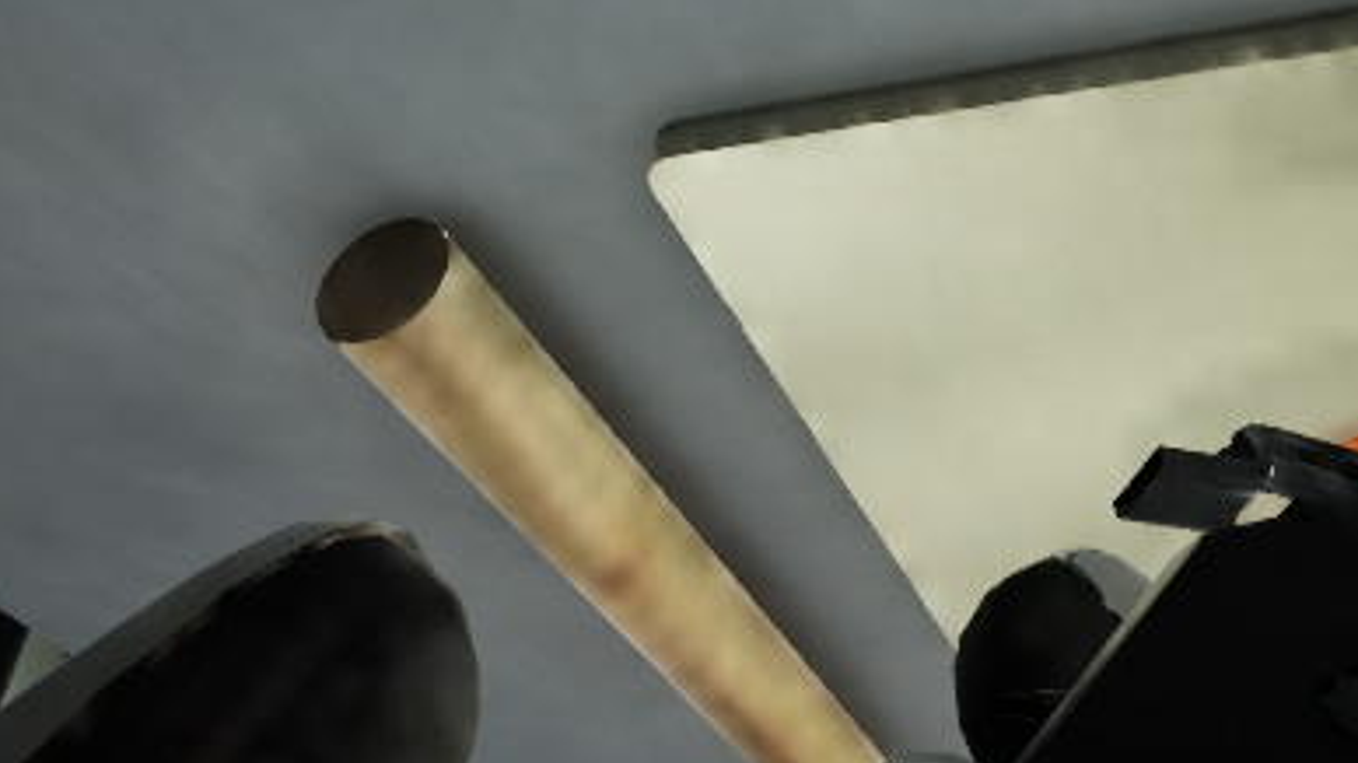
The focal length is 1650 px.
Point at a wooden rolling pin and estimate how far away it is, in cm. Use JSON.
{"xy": [390, 295], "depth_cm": 27.5}
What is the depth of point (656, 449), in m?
0.341
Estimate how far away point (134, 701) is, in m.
0.116
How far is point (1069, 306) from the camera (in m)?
0.269
